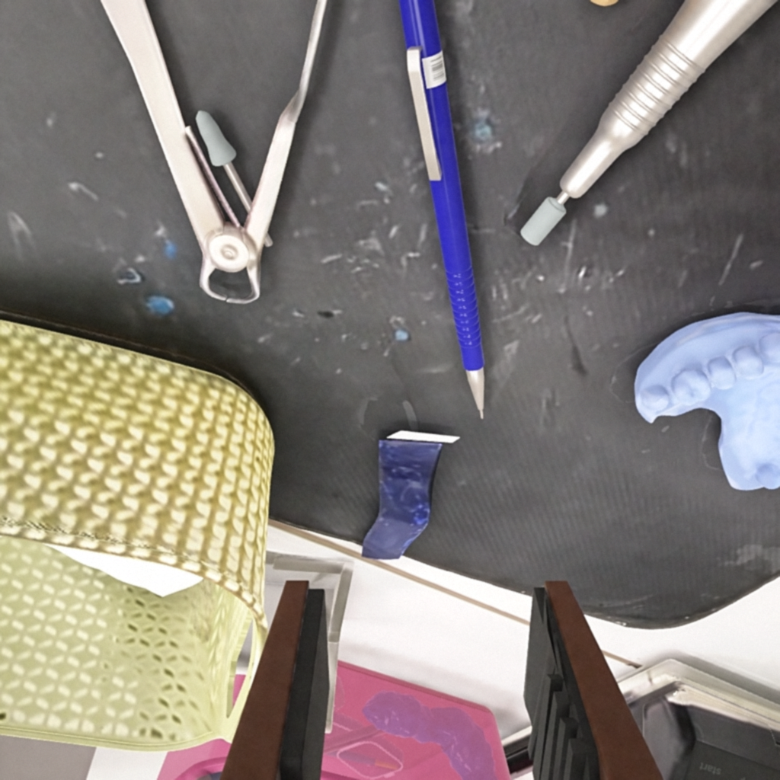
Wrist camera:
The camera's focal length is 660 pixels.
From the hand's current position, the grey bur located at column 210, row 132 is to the left.
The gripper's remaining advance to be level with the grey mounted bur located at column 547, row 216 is 8 centimetres.
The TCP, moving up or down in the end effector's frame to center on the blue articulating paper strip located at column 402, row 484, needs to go 4 centimetres down.
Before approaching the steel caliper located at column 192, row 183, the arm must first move 6 centimetres left and 7 centimetres up.
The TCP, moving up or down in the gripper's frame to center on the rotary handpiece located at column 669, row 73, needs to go 10 centimetres up.
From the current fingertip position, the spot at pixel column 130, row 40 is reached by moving 7 centimetres left, 11 centimetres up and 8 centimetres forward.
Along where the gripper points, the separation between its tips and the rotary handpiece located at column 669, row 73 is 6 centimetres.
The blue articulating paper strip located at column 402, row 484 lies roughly 13 centimetres from the fingertips.
